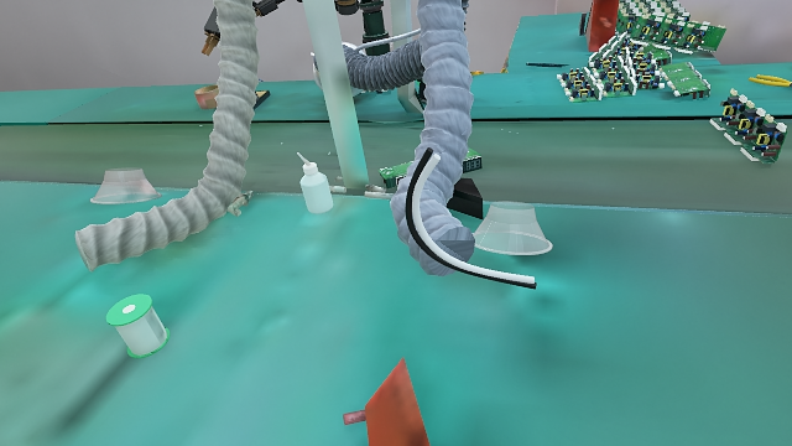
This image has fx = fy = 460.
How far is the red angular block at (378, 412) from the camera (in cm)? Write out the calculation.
Physical span ≈ 8.0 cm
Endpoints: (344, 422), (416, 401)
Apparent span = √((416 − 344)² + (422 − 401)²) = 75 px
Depth = focal length × physical span ÷ apparent span = 460 × 8.0 ÷ 75 = 49.1 cm
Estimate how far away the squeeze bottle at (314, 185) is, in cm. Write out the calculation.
Physical span ≈ 10.4 cm
Endpoints: (308, 161), (321, 213)
Apparent span = √((321 − 308)² + (213 − 161)²) = 54 px
Depth = focal length × physical span ÷ apparent span = 460 × 10.4 ÷ 54 = 88.6 cm
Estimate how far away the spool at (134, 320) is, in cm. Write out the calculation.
Physical span ≈ 8.5 cm
Endpoints: (122, 299), (154, 352)
Apparent span = √((154 − 122)² + (352 − 299)²) = 62 px
Depth = focal length × physical span ÷ apparent span = 460 × 8.5 ÷ 62 = 63.1 cm
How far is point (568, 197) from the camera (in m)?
0.841
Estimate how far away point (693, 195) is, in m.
0.799
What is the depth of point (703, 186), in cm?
81.7
